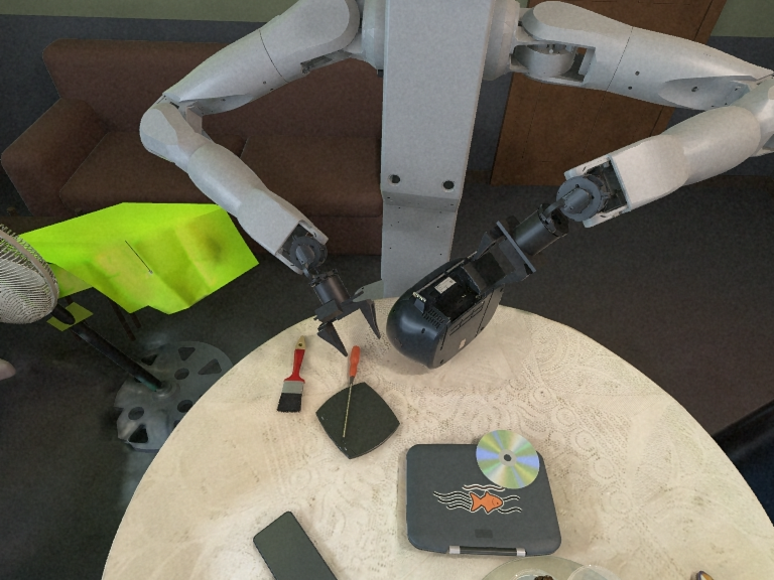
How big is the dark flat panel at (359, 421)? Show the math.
Real size ≈ 15.0 cm
Endpoints: (337, 392), (378, 447)
Size in pixels = sqrt((378 - 337)^2 + (447 - 392)^2) = 69 px
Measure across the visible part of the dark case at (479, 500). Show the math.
Real size ≈ 26.6 cm
Endpoints: (406, 500), (553, 500)
Size in pixels = 553 - 406 = 147 px
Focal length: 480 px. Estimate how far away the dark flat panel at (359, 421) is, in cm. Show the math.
Depth = focal length * real size / size in pixels = 480 * 15.0 / 69 = 104.3 cm
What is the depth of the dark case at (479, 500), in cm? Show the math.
Depth = focal length * real size / size in pixels = 480 * 26.6 / 147 = 86.9 cm
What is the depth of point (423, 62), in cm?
87.6
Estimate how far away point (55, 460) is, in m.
1.760
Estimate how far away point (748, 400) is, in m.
2.045
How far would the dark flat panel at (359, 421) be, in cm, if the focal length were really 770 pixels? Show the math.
Depth = focal length * real size / size in pixels = 770 * 15.0 / 69 = 167.4 cm
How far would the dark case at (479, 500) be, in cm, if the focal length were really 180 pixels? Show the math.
Depth = focal length * real size / size in pixels = 180 * 26.6 / 147 = 32.6 cm
